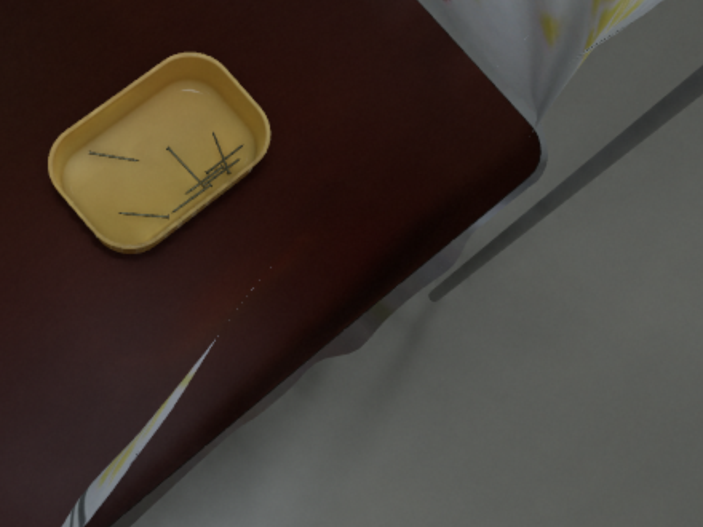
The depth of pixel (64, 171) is one hundred thirteen centimetres.
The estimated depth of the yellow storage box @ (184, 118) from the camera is one hundred eighteen centimetres.
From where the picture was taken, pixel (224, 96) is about one hundred eighteen centimetres away.
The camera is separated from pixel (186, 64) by one hundred sixteen centimetres.
